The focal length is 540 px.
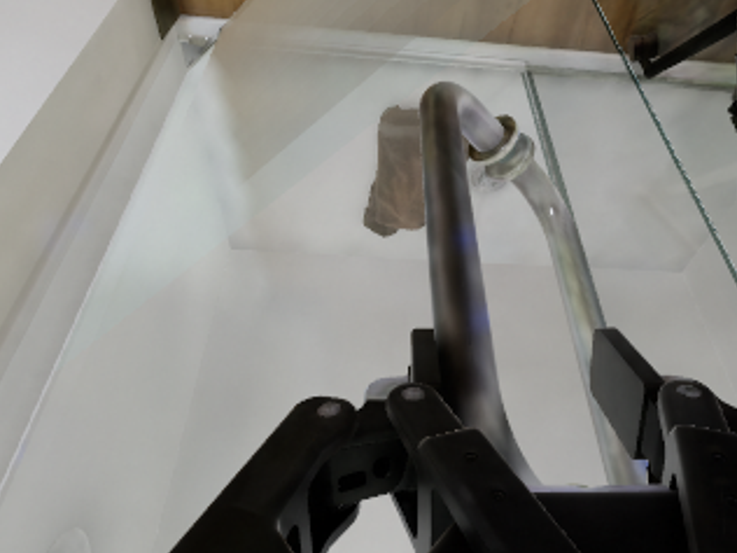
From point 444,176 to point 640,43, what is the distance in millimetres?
1191

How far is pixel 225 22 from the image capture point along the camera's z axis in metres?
1.197

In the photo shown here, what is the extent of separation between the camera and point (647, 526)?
0.270 ft

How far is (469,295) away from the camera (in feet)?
0.553

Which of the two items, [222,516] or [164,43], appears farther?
[164,43]

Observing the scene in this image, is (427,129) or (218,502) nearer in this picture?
(218,502)

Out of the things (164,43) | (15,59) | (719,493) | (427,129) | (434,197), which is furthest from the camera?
(164,43)

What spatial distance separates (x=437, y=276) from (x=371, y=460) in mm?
77

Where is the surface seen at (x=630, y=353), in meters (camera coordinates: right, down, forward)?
(0.072, 0.021, 0.140)

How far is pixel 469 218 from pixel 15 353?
0.718 metres

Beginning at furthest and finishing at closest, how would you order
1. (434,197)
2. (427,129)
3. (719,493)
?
(427,129) → (434,197) → (719,493)

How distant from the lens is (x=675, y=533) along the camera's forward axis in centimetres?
8.1

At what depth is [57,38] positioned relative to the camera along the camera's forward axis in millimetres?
859

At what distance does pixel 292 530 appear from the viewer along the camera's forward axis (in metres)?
0.098

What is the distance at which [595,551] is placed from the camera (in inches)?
3.09

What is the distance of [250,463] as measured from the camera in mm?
100

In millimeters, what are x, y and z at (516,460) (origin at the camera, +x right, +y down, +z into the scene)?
(40, 49, 141)

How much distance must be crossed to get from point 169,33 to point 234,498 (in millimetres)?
1271

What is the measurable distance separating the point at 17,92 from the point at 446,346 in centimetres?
82.3

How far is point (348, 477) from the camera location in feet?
0.378

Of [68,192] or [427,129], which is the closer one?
[427,129]

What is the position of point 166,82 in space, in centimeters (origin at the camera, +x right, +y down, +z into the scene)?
(-41.5, -40.5, 118.0)

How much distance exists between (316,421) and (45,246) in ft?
2.582
